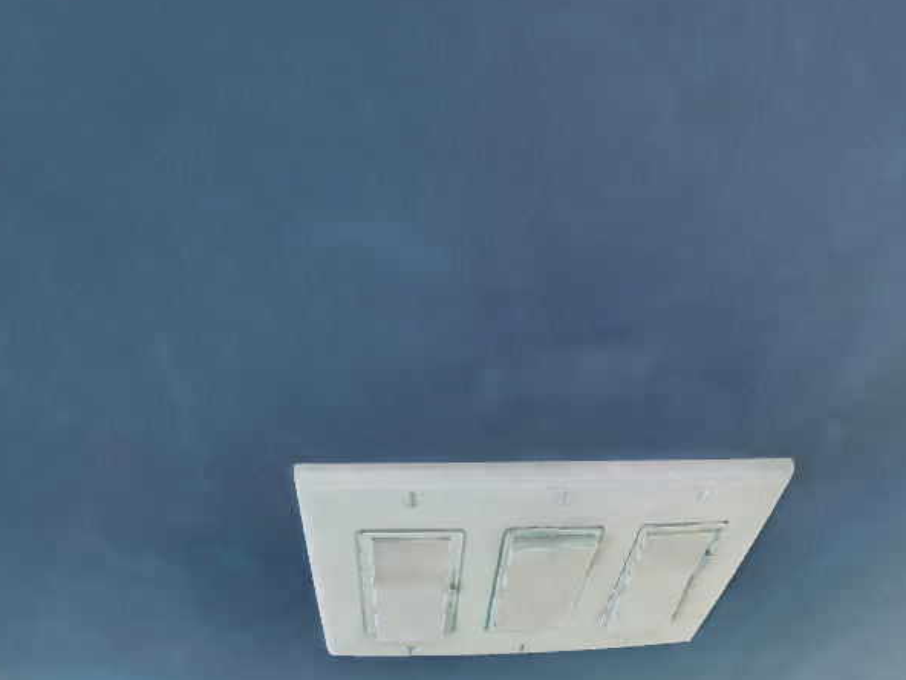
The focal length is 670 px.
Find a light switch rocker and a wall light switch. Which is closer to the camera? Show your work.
Light switch rocker: at (417, 605), depth ≈ 23.5 cm
Wall light switch: at (447, 501), depth ≈ 19.9 cm
Compare the depths: 19.9 < 23.5
Closer to the camera: wall light switch
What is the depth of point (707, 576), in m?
0.235
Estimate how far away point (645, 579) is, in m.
0.230
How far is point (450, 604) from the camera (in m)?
0.238
